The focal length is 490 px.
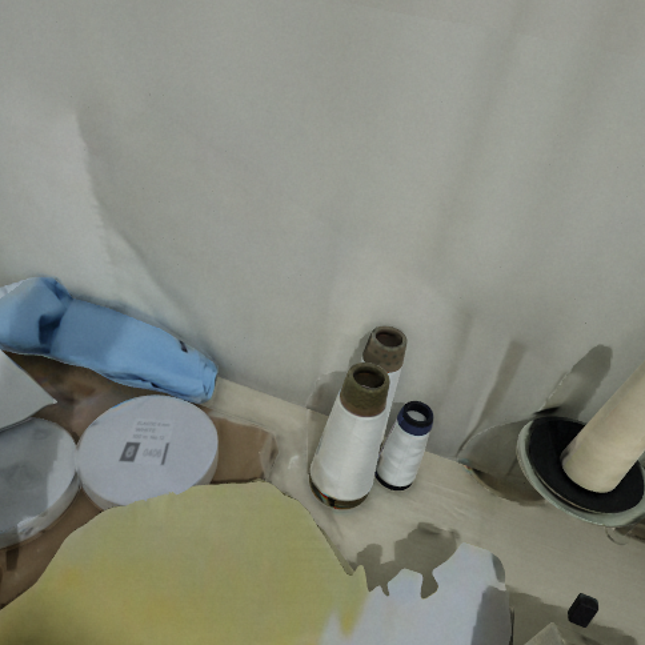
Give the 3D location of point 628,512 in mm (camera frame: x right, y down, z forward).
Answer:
(284, 179, 456)

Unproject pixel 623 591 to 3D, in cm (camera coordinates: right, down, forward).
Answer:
(32.1, 29.0, 51.7)

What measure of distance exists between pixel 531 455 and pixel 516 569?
0.140 meters

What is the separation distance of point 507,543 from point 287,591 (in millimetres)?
280

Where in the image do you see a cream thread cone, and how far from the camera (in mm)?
[624, 413], 412 mm

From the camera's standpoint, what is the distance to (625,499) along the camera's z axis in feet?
1.499

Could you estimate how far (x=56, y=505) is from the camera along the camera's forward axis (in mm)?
472

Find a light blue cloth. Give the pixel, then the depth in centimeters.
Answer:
[28, 321], 63.2 centimeters

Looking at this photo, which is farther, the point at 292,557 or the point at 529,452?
the point at 529,452

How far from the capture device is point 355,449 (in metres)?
0.490

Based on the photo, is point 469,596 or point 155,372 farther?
point 155,372

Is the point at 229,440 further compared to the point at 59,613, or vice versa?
the point at 229,440

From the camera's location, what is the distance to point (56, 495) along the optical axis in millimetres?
472

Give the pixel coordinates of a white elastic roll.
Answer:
(171,439)

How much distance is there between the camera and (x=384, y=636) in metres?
0.357

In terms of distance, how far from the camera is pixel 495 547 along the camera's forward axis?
537 millimetres

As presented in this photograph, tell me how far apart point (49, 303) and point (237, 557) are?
1.477 ft

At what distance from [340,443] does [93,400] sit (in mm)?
338

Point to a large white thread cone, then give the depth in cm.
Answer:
(351,483), 51.7 cm

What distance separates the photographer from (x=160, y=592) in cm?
40.0

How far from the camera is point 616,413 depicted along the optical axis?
0.419 m
